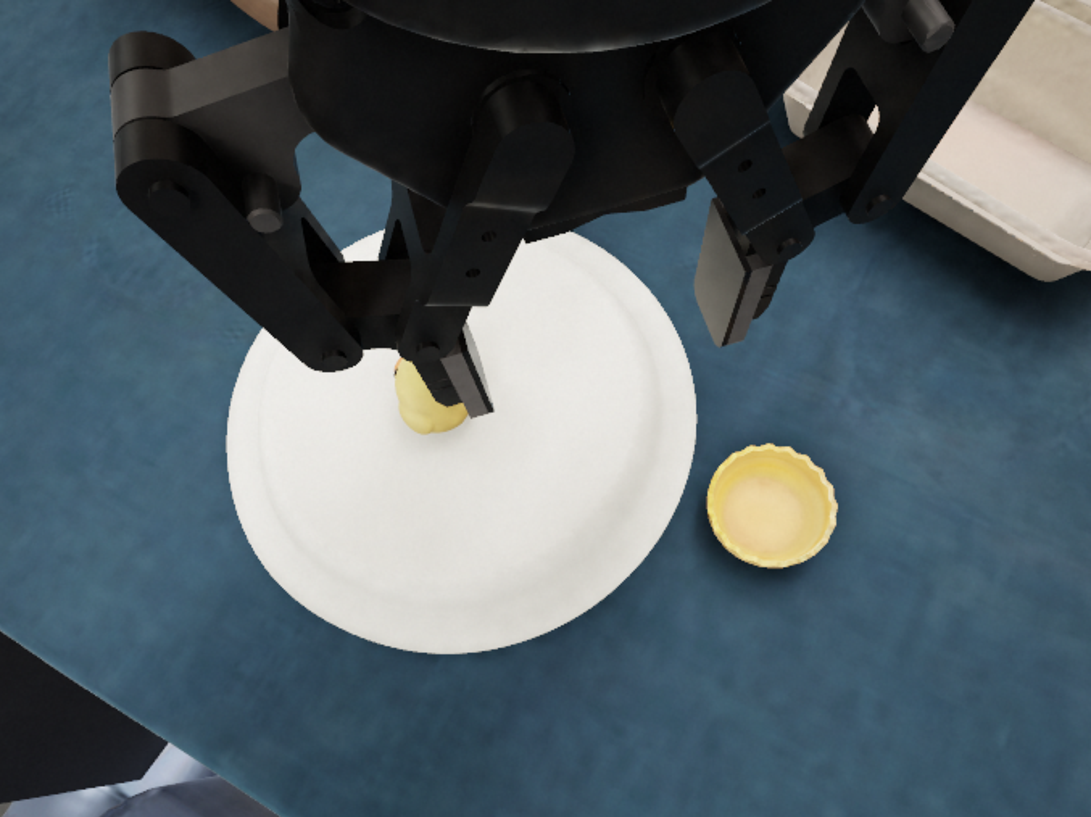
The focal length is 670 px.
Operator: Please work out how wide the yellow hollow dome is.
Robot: Maybe 4.7 cm.
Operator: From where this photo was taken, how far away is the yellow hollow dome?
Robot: Its depth is about 26.6 cm.
